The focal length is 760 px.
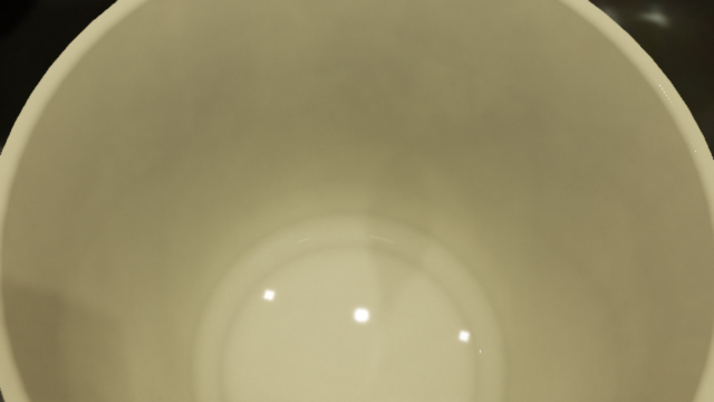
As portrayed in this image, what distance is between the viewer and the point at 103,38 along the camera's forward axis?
99mm

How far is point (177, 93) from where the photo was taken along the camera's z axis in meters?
0.116

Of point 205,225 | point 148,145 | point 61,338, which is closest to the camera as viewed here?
point 61,338

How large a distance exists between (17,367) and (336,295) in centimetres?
10.3

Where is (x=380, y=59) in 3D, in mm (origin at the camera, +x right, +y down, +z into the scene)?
(4, -23, 127)

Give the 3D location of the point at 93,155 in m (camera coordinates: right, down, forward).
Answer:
(-0.036, -0.006, 0.105)

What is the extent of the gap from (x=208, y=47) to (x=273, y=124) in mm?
29

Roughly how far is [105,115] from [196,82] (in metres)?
0.018

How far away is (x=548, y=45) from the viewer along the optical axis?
10.9 cm

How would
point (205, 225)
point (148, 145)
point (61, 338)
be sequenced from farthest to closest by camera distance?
1. point (205, 225)
2. point (148, 145)
3. point (61, 338)

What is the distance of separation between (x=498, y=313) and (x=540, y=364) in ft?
0.077

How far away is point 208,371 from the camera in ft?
0.549

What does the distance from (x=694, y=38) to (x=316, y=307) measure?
0.447 ft

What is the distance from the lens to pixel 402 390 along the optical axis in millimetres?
171

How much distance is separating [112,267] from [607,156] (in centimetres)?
7.6

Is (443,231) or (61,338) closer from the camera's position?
(61,338)

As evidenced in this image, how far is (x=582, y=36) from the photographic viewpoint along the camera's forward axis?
0.342 ft

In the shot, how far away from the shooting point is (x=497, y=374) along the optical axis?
0.548ft

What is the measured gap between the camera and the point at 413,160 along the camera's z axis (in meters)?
0.155

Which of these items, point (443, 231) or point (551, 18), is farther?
point (443, 231)

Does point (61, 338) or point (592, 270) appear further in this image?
point (592, 270)

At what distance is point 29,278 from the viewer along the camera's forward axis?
91 mm

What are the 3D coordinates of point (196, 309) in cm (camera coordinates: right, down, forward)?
(-3.5, 2.4, 16.6)
